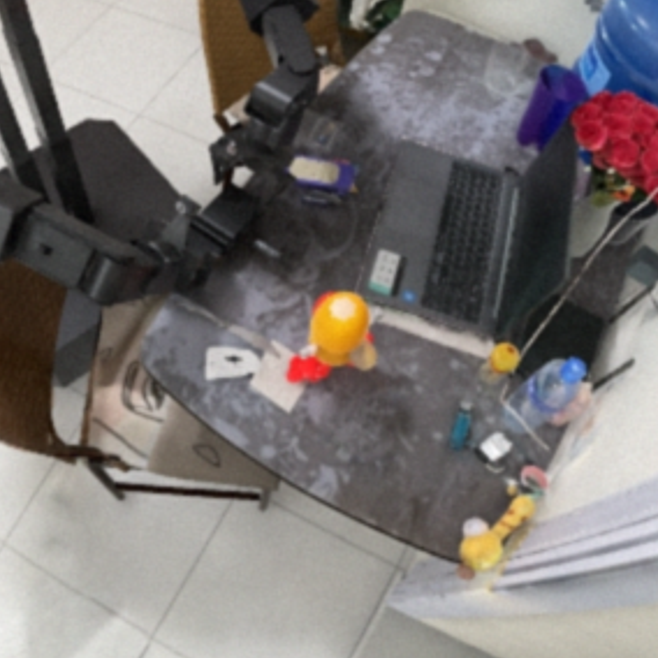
In camera coordinates, the red rose bouquet at <656, 144> has a depth of 0.881 metres.
Measured from the camera, the spot at pixel <434, 244> is 1.148 metres away.
The Euclidean distance from the grey laptop at <446, 251> to the yellow duck toy at <337, 327> measures 0.360 metres.
Weighing the spot at pixel <330, 128> against the spot at pixel <443, 471> for camera distance, the nearer is the spot at pixel <443, 471>.
The vector from the red rose bouquet at <656, 144> to the spot at pixel <195, 344> has a length of 0.761 metres.
The range from the camera to the yellow duck toy at <337, 327> is 0.869 metres.
The clear water bottle at <543, 397> sits 0.906 metres from the camera.
